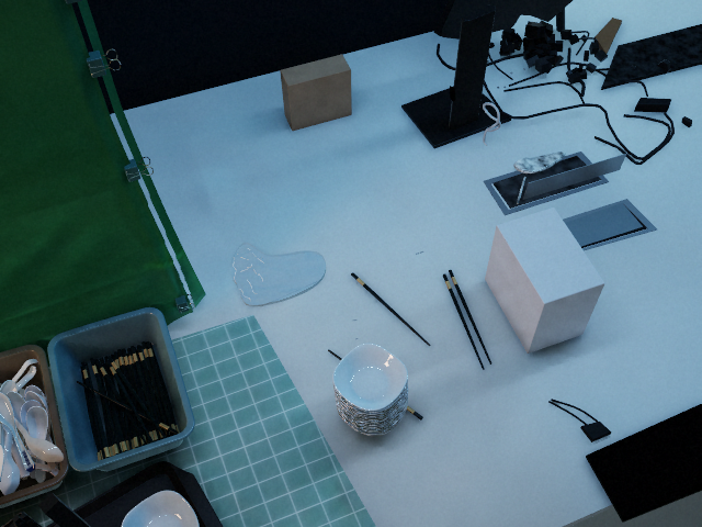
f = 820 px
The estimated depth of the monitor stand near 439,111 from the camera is 207 cm.
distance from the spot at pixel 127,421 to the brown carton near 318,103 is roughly 89 cm
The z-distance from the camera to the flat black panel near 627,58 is 217 cm.
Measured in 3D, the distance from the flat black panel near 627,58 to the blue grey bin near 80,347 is 155 cm.
